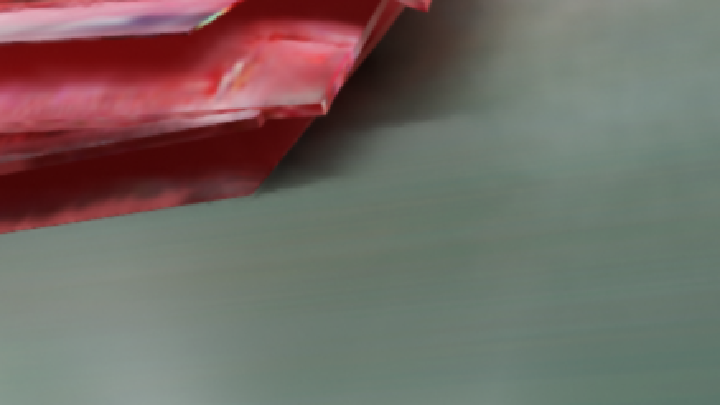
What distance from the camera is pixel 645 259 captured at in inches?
5.06

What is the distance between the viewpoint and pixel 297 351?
5.03 inches

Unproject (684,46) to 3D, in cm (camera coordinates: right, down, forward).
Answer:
(6.0, -2.9, 20.4)

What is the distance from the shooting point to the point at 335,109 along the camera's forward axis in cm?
22.0

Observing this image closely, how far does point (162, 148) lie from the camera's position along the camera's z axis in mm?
202

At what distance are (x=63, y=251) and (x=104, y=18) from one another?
4.1cm

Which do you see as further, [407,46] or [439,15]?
[439,15]

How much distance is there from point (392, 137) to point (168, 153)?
0.04 metres

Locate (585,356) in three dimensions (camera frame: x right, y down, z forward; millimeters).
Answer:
(23, 15, 112)

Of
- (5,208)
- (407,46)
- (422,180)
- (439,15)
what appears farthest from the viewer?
(439,15)

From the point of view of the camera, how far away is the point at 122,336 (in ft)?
0.47

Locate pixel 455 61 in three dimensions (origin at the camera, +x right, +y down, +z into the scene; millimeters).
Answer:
(20, -29, 232)

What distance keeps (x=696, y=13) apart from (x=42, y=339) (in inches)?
5.68

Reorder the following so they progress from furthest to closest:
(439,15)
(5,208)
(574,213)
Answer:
(439,15) > (5,208) > (574,213)

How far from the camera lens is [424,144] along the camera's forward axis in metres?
0.19

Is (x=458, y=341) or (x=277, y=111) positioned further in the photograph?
(x=277, y=111)

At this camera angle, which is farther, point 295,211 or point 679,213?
point 295,211

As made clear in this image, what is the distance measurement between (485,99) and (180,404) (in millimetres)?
99

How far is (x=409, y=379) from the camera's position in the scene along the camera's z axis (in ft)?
0.38

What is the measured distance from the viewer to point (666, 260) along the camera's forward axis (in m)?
0.13

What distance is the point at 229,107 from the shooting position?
0.598ft

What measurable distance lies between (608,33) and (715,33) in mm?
24

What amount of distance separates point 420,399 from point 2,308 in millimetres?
76
